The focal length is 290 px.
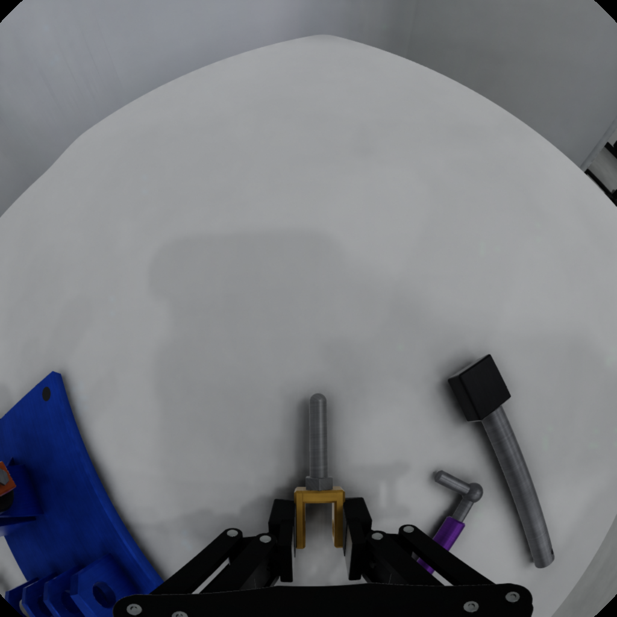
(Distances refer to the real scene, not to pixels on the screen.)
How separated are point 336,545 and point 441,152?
0.827ft

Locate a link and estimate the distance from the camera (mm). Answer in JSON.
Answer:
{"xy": [473, 496], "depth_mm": 92}

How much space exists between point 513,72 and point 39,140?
2.477 feet

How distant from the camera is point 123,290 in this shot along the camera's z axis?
13.9 centimetres

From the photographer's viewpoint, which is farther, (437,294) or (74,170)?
(74,170)

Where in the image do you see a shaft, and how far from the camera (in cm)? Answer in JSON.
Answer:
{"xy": [482, 381], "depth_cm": 10.9}

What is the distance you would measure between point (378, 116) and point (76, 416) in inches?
11.85

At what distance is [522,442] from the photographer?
10.8 centimetres

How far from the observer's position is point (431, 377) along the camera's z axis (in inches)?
4.85

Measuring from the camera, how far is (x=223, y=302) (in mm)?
137

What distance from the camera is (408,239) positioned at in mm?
153

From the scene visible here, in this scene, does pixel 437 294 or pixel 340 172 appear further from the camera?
pixel 340 172

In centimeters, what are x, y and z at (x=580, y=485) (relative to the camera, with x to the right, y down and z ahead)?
(16.2, 10.5, 9.3)

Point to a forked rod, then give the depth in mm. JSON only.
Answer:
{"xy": [317, 405], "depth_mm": 108}

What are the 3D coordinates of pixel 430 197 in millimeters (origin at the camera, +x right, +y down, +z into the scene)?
(79, -72, 167)

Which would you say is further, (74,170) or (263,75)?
(263,75)

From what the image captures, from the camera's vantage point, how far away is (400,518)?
0.323 ft

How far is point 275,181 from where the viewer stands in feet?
0.555

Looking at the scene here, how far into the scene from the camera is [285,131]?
0.192 metres

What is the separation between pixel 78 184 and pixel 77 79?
0.144 meters
